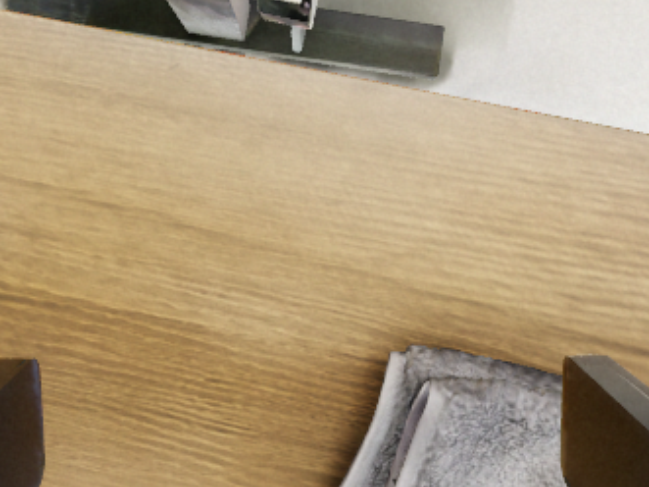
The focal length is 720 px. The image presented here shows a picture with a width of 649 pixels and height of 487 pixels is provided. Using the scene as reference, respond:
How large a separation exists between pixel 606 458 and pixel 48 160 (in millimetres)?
236

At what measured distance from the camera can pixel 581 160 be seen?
287mm

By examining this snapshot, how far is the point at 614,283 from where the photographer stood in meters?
0.291

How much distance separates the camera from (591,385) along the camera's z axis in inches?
4.41

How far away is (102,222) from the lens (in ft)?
0.925

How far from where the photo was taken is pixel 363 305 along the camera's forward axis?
288 mm

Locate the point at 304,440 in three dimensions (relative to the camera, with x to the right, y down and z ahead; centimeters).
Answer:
(-0.8, 7.5, 29.1)

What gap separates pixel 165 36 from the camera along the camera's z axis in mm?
926

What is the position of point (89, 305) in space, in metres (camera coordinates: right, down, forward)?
(-0.093, 0.023, 0.284)

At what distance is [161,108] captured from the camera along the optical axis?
0.917 ft

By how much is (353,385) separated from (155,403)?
0.255ft

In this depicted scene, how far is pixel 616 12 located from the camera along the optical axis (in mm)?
991

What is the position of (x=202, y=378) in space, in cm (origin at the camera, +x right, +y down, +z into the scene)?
(-4.8, 5.1, 28.8)

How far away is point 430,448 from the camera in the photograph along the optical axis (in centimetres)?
26.6
